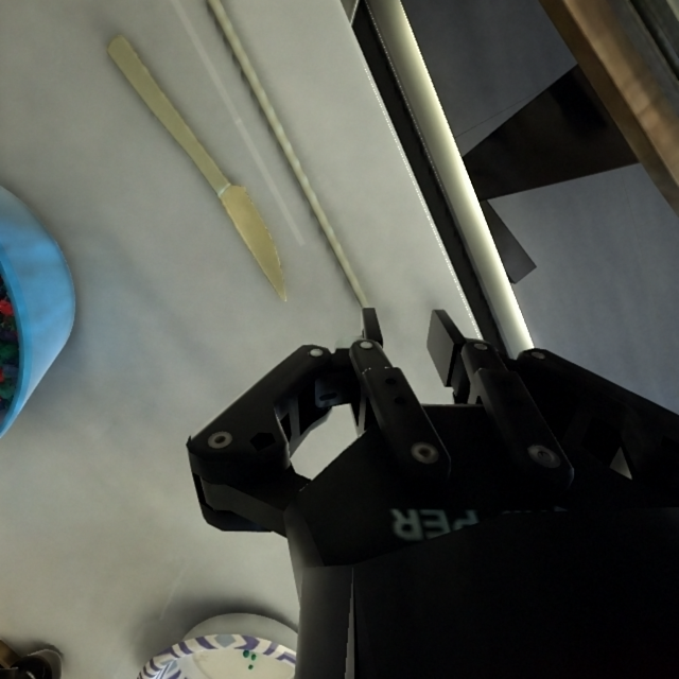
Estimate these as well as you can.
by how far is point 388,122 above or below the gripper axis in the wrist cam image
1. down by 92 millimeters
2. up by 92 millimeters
2

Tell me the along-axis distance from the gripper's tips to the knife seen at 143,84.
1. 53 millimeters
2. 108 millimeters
1

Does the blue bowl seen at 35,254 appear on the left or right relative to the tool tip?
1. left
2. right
1

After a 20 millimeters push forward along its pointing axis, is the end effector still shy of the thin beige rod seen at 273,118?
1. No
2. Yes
2

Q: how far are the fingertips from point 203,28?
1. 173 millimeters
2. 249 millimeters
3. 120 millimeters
1

